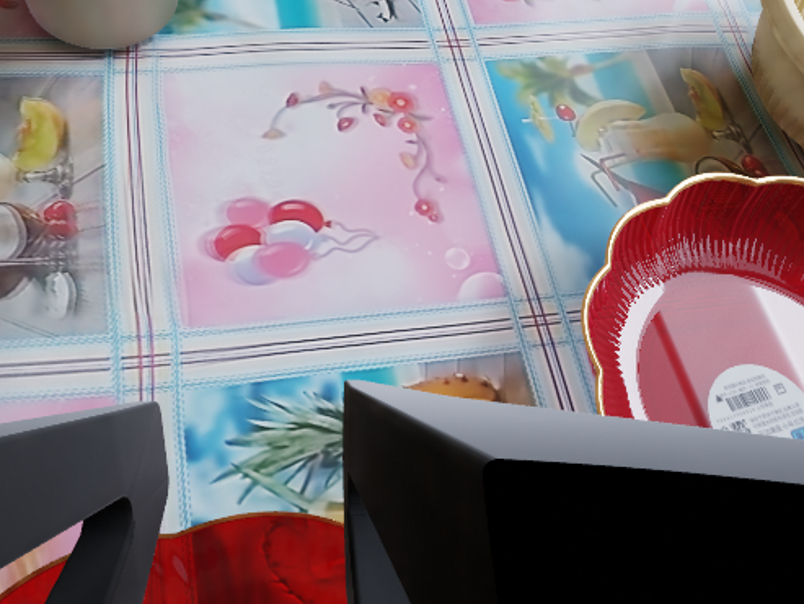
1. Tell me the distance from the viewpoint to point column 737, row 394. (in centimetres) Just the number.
21.6
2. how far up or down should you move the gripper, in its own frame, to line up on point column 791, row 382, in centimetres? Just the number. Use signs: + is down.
+5.0
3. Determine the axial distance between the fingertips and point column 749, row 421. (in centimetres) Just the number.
11.9
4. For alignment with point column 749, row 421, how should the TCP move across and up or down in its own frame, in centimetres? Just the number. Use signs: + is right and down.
[+16.9, +6.1]
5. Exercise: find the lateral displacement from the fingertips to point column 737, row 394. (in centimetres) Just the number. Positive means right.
+16.7
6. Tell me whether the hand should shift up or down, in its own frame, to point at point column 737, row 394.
down
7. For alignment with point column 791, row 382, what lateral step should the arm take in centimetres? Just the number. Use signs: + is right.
+19.1
